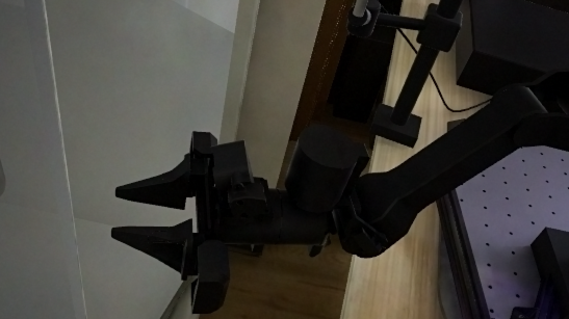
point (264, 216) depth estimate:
485 millimeters
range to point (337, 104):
2160 millimeters
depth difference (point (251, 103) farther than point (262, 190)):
788 millimeters
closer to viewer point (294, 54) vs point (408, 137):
point (408, 137)
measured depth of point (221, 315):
1450 millimeters
